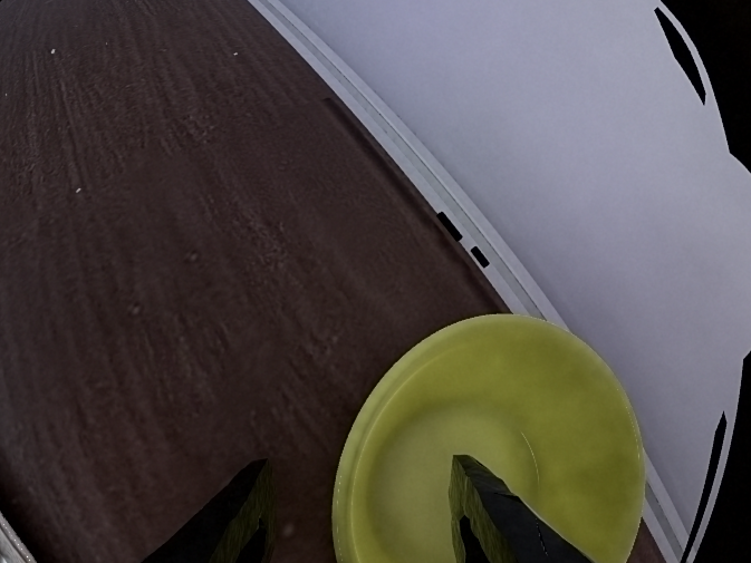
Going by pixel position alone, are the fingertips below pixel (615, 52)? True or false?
True.
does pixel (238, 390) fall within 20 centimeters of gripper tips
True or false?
True
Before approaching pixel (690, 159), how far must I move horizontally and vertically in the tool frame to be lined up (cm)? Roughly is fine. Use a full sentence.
To line the gripper up with pixel (690, 159) in its own frame, it should move 14 centimeters right and 8 centimeters up.
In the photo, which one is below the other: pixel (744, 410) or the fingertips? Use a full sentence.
In the photo, the fingertips are below pixel (744, 410).
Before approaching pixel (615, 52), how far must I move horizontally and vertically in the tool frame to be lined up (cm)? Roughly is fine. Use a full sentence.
The in-plane displacement from the gripper axis to pixel (615, 52) amounts to 11 centimeters right and 12 centimeters up.
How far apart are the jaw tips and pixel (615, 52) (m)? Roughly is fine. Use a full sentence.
The distance from the fingertips to pixel (615, 52) is 0.19 meters.
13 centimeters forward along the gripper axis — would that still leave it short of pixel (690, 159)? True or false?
False
